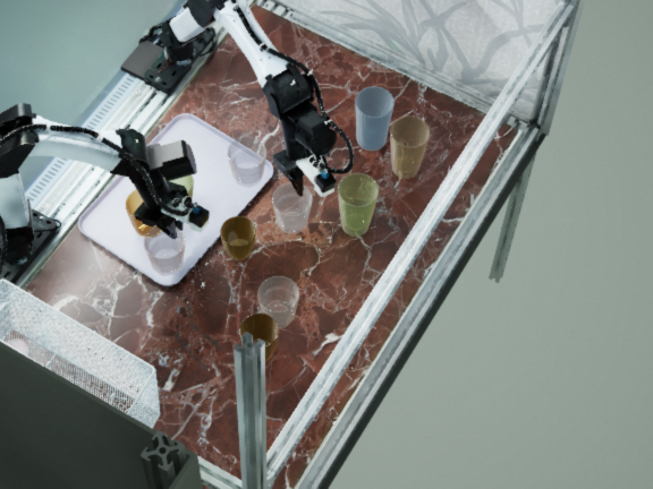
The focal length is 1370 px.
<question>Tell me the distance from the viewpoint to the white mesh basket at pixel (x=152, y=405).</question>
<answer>It's about 2.42 meters away.</answer>
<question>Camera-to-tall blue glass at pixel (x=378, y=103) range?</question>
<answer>Its depth is about 2.98 meters.</answer>
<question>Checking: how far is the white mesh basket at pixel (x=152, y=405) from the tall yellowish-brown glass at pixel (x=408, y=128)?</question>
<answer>About 0.88 meters, straight-line.</answer>
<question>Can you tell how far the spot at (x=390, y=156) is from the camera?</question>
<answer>Close to 3.01 meters.</answer>
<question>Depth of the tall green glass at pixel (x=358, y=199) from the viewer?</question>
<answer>It's about 2.89 meters away.</answer>
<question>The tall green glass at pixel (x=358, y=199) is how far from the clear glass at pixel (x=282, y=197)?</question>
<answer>approx 0.16 meters</answer>
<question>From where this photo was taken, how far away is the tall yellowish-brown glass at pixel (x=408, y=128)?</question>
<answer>Close to 2.93 meters.</answer>
